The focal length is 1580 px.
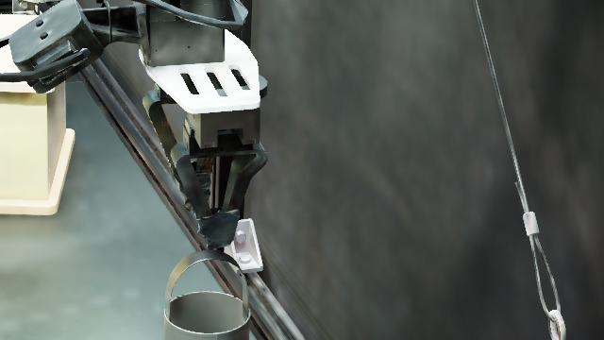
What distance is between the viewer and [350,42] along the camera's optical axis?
913mm

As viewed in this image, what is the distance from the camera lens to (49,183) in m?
1.22

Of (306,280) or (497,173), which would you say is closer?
(497,173)

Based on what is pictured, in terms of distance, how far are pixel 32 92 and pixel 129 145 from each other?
6.70 inches

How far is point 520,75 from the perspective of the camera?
72.8 centimetres

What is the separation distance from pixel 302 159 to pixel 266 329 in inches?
4.61

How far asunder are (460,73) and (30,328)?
40.5 centimetres

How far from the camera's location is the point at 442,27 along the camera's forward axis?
799 mm

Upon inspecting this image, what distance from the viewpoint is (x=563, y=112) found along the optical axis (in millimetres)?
695

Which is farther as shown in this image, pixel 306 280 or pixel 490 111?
pixel 306 280

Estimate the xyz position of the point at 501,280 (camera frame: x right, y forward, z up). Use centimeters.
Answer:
(9.7, 76.8, -5.4)

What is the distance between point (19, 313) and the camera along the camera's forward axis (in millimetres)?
1072

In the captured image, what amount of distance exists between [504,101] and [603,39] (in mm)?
95

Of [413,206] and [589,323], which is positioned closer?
[589,323]

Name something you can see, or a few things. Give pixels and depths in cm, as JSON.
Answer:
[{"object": "round ring", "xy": [233, 321], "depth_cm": 104.6}]

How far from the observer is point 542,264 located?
728mm

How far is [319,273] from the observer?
3.286 feet

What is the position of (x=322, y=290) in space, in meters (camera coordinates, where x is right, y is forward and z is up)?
(0.013, 1.000, -0.076)
